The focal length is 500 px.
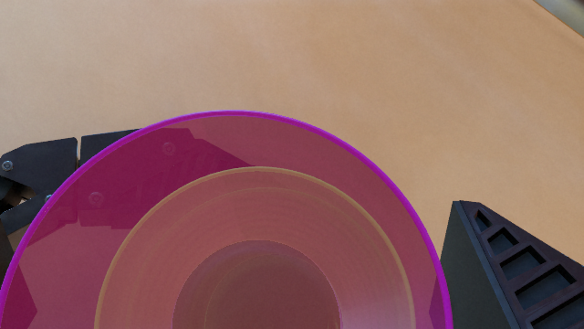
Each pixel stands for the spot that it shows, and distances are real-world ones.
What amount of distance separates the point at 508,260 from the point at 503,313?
0.01 m

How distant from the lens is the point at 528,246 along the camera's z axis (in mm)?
73

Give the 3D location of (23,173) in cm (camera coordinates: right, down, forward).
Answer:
(-8.0, 0.3, 14.9)

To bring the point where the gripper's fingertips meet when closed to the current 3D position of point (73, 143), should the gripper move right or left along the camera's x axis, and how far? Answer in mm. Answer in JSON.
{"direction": "left", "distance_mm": 57}

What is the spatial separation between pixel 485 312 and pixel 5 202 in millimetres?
141

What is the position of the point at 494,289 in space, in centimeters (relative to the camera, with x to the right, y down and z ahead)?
(2.7, 1.7, 6.6)

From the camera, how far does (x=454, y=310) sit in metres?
0.08

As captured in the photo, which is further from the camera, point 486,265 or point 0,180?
point 0,180

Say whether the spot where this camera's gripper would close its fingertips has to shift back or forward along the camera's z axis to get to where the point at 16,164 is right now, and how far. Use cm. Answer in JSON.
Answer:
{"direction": "forward", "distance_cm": 5.1}

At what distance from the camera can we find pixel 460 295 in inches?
3.11

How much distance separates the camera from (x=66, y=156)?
154mm

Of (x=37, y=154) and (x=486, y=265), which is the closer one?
(x=486, y=265)

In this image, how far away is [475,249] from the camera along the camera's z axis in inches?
2.86

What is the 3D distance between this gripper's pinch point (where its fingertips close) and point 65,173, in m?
0.08

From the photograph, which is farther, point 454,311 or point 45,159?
point 45,159

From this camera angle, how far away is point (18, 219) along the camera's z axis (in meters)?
0.14

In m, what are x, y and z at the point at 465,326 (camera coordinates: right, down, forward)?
(0.027, 0.025, 0.077)

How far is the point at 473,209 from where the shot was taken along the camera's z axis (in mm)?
80

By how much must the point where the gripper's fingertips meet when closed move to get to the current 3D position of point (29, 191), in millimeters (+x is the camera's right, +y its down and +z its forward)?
(-70, -4, 58)

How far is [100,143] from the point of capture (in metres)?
0.16

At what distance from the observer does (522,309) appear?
0.208ft

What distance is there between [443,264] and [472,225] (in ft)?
0.04

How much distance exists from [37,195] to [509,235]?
0.426 feet
